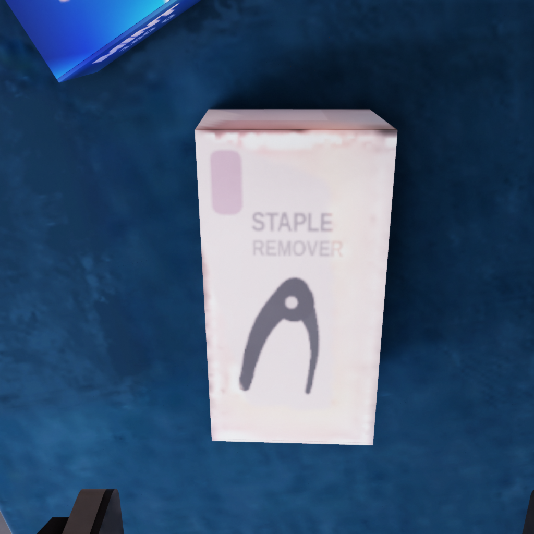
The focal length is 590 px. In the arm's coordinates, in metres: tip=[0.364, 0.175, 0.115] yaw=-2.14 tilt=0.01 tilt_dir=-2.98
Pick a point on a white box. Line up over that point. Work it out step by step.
White box: pixel (308, 304)
Spot straight below the gripper: (298, 306)
Error right in the image ≈ 0.004 m
Error up in the image ≈ 0.001 m
Image right, in the arm's axes = (cos(yaw), sin(yaw)) = (cos(-2.14), sin(-2.14)) = (-0.539, -0.842)
Image up, in the arm's axes = (-sin(yaw), cos(yaw)) = (0.842, -0.539)
Move = error right · image right + error up · image up = 0.004 · (-0.539, -0.842) + 0.001 · (0.842, -0.539) = (-0.001, -0.004) m
Goal = tip + move = (0.364, 0.175) + (-0.001, -0.004) = (0.363, 0.171) m
Length of the move = √((-0.001)² + (-0.004)²) = 0.004 m
Lined up before moving (within 0.02 m)? 0.004 < 0.02, so yes
